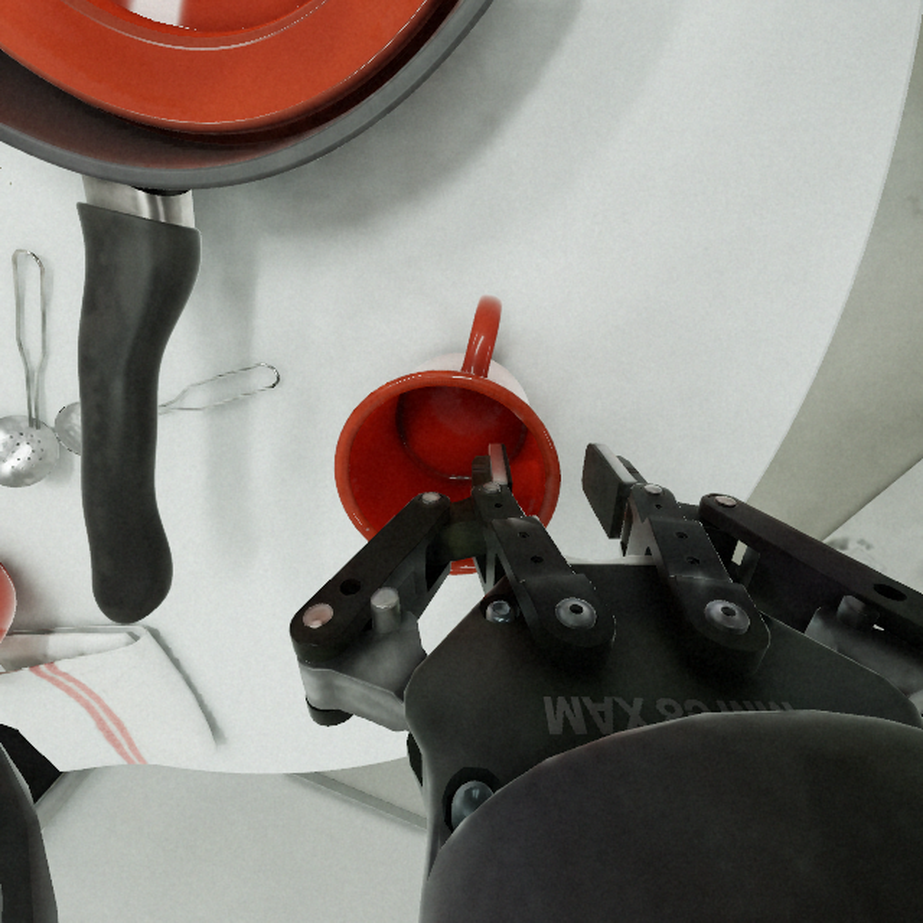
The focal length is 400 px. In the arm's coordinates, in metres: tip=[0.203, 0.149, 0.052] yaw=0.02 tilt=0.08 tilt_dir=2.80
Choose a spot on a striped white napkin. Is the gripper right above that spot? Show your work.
Striped white napkin: at (78, 675)
Going straight down, the gripper lands at: (534, 426)
Error right in the image ≈ -0.356 m
Error up in the image ≈ -0.224 m
Image right, in the arm's axes = (cos(yaw), sin(yaw)) = (cos(0.02), sin(0.02)) = (1.000, 0.020)
Image up, in the arm's axes = (-sin(yaw), cos(yaw)) = (-0.020, 1.000)
Move = error right × image right + error up × image up = -0.356 × (1.000, 0.020) + (-0.224) × (-0.020, 1.000) = (-0.352, -0.231) m
New position = tip + move = (0.203, 0.149) + (-0.352, -0.231) = (-0.149, -0.082) m
Distance to move = √((-0.352)² + (-0.231)²) = 0.421 m
Lined up (within 0.02 m)? 0.421 ≥ 0.02, so no
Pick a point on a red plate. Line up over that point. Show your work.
Red plate: at (274, 134)
Going straight down, the gripper lands at: (534, 426)
Error right in the image ≈ -0.112 m
Error up in the image ≈ 0.123 m
Image right, in the arm's axes = (cos(yaw), sin(yaw)) = (cos(0.02), sin(0.02)) = (1.000, 0.020)
Image up, in the arm's axes = (-sin(yaw), cos(yaw)) = (-0.020, 1.000)
Move = error right × image right + error up × image up = -0.112 × (1.000, 0.020) + 0.123 × (-0.020, 1.000) = (-0.114, 0.121) m
New position = tip + move = (0.203, 0.149) + (-0.114, 0.121) = (0.089, 0.270) m
Distance to move = √((-0.114)² + 0.121²) = 0.166 m
Lined up before moving (within 0.02 m)? 0.166 ≥ 0.02, so no
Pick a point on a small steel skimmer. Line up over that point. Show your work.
Small steel skimmer: at (25, 426)
Going straight down, the gripper lands at: (534, 426)
Error right in the image ≈ -0.322 m
Error up in the image ≈ -0.014 m
Image right, in the arm's axes = (cos(yaw), sin(yaw)) = (cos(0.02), sin(0.02)) = (1.000, 0.020)
Image up, in the arm's axes = (-sin(yaw), cos(yaw)) = (-0.020, 1.000)
Move = error right × image right + error up × image up = -0.322 × (1.000, 0.020) + (-0.014) × (-0.020, 1.000) = (-0.322, -0.020) m
New position = tip + move = (0.203, 0.149) + (-0.322, -0.020) = (-0.119, 0.129) m
Distance to move = √((-0.322)² + (-0.020)²) = 0.323 m
Lined up before moving (within 0.02 m)? 0.323 ≥ 0.02, so no
